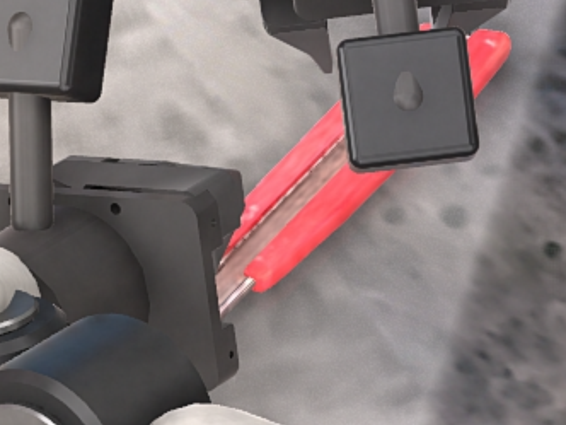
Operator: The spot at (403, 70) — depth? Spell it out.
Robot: One hundred ninety-nine centimetres.
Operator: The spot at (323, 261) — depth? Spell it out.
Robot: Two hundred thirteen centimetres.
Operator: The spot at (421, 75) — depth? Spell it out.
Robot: One hundred ninety-nine centimetres.
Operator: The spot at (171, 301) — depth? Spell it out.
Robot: Two hundred two centimetres.
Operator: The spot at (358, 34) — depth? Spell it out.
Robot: Two hundred eighteen centimetres.
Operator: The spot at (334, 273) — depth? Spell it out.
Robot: Two hundred thirteen centimetres.
